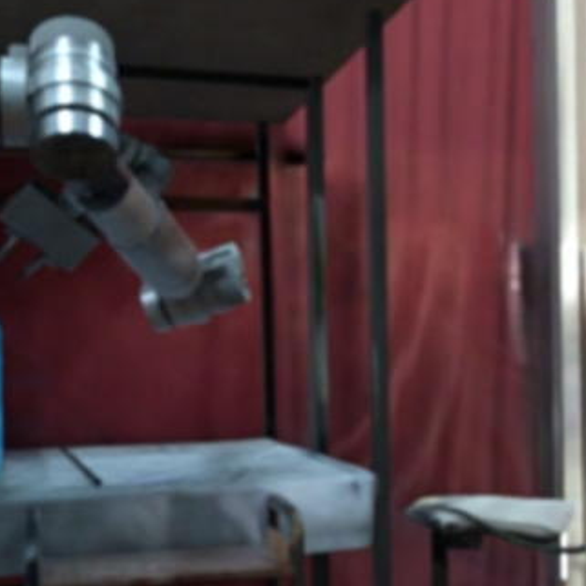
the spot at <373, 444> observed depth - 1.42 meters
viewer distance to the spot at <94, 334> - 2.02 meters
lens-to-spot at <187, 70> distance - 1.74 meters
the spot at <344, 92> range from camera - 2.21 meters
